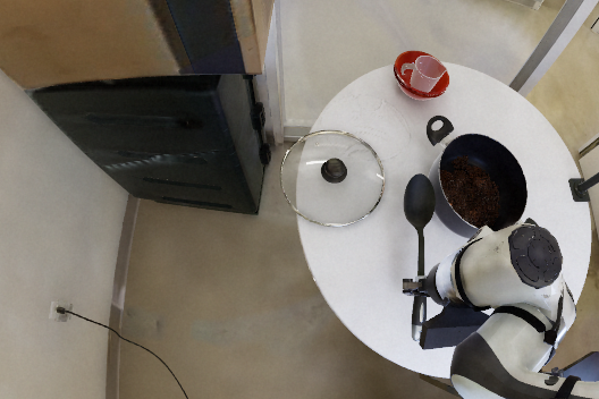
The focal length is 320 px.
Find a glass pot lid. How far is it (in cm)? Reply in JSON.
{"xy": [313, 176], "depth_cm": 72.7}
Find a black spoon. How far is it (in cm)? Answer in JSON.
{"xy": [421, 214], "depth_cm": 64.9}
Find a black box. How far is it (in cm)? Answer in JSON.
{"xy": [214, 132], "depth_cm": 79.7}
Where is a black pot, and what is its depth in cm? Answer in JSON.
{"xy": [499, 156], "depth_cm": 71.5}
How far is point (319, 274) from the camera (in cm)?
66.2
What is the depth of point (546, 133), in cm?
83.6
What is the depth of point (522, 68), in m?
1.10
